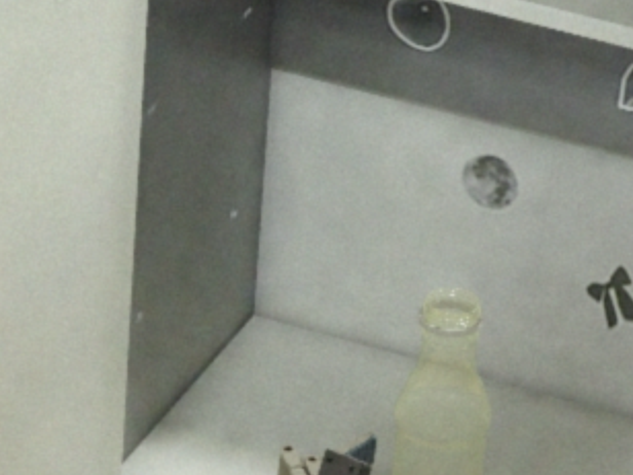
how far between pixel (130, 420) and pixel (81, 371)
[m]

0.18

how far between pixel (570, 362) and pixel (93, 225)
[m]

0.45

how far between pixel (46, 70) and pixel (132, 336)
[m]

0.35

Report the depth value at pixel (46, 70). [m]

2.96

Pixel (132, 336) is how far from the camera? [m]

3.27

